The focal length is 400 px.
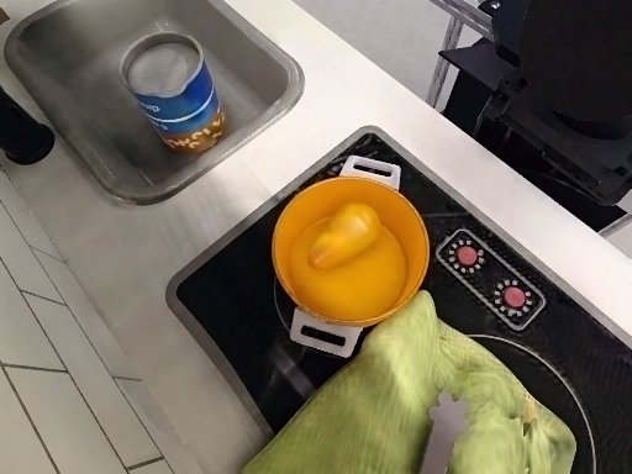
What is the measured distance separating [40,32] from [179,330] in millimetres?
318

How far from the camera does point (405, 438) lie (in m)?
0.206

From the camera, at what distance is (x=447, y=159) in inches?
11.29

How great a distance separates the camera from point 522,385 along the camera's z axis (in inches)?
8.72

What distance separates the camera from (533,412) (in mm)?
216

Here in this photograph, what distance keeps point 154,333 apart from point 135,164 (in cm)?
18.0

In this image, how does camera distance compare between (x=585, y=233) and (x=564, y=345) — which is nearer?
(x=564, y=345)

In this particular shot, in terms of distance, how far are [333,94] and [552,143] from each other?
0.524 feet

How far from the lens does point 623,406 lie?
0.217m

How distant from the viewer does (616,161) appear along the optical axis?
222 mm

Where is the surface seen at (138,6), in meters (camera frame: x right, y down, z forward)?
(-0.180, -0.234, 0.402)

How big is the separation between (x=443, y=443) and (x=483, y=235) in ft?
0.426

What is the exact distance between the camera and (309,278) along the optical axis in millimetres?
250

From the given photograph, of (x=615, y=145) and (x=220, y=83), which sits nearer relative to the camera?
(x=615, y=145)

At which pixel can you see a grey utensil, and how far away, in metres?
[441, 449], 0.195 metres

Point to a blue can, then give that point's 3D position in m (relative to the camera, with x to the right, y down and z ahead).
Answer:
(189, 124), at (-0.106, -0.095, 0.332)

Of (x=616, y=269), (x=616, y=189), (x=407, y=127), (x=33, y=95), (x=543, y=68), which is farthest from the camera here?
(x=33, y=95)

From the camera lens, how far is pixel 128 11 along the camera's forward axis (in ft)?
1.308

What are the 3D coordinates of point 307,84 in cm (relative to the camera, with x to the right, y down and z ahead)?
(-0.6, -12.3, 31.9)
